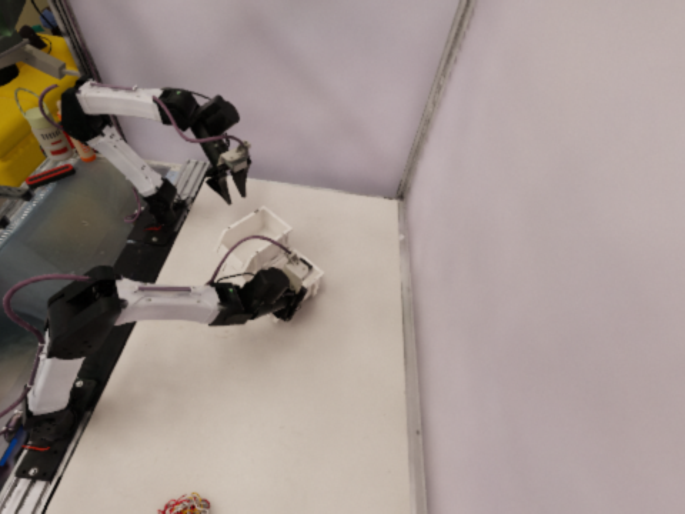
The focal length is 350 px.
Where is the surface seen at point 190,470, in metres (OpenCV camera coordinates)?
(-0.316, 0.441, 0.718)

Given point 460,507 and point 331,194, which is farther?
point 331,194

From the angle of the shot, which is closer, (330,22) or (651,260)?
(651,260)

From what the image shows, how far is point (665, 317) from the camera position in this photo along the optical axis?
0.31 meters

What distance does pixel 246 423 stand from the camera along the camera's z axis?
2.582 ft

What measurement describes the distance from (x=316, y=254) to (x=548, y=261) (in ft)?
2.38

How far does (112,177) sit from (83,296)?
834 mm

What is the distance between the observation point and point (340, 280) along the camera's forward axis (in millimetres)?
1060

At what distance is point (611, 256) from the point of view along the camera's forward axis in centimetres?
37.7

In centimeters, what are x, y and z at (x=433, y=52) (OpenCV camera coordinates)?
(24.8, -56.8, 99.1)

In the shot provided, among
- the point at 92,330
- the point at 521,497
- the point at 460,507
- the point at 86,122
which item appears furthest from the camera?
the point at 86,122

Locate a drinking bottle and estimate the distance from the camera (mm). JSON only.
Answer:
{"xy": [52, 134], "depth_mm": 1149}

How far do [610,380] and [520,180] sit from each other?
0.32 m

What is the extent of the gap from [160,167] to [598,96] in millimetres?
1288

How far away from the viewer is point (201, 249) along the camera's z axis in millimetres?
1064

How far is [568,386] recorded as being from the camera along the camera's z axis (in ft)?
1.35

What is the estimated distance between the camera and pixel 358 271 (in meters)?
1.09

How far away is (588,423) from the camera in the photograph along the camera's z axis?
0.38m
